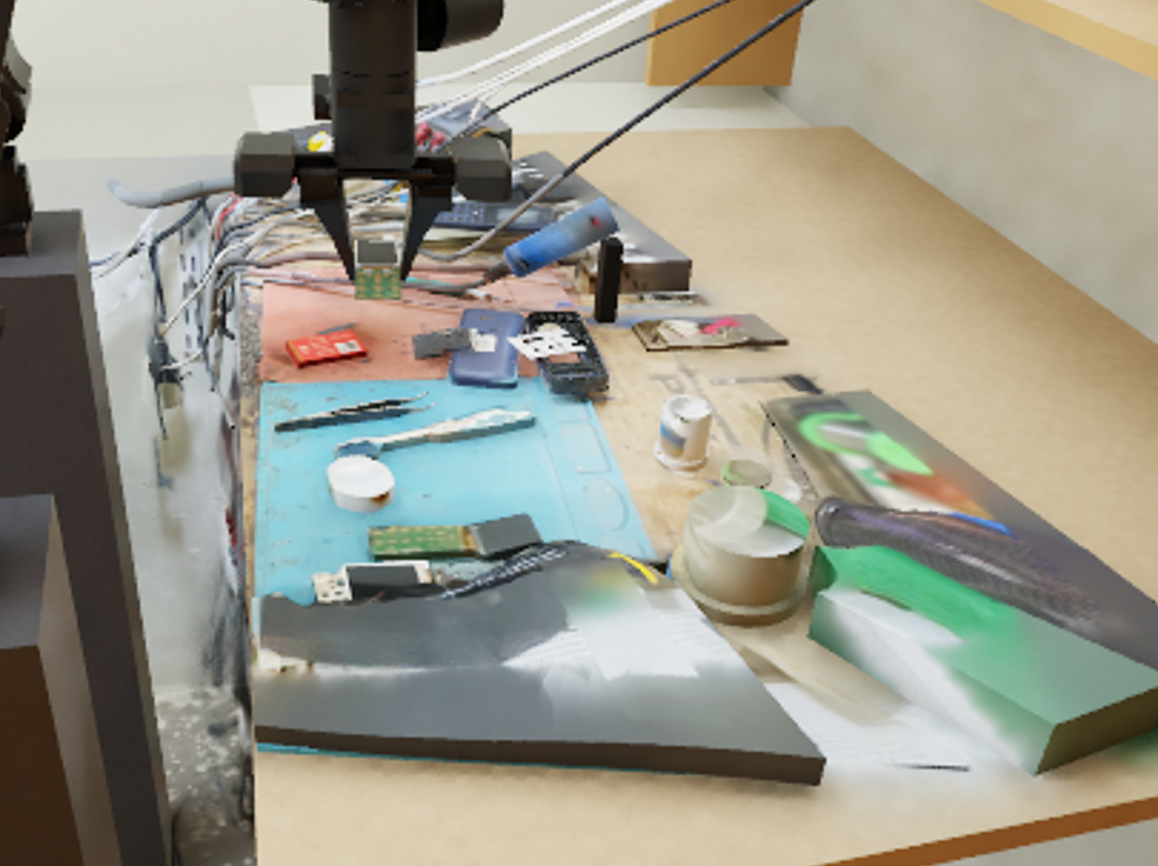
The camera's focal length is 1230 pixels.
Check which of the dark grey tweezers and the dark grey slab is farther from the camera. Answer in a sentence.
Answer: It's the dark grey tweezers.
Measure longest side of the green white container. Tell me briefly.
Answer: Somewhere around 17.5 cm.
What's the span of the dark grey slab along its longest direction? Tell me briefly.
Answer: Probably 25.2 cm.
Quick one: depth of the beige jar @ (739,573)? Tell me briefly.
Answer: Somewhere near 67.7 cm.
